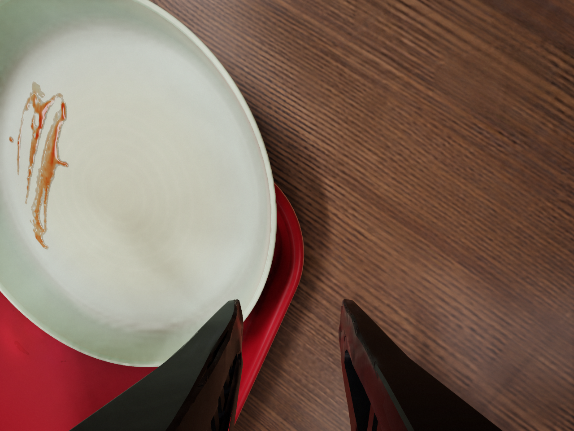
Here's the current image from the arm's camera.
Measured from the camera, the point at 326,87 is 16 cm away.
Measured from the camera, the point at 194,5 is 17 cm away.
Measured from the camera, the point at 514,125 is 15 cm away.
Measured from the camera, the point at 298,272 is 16 cm away.
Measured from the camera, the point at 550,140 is 15 cm away.
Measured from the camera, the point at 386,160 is 16 cm away.
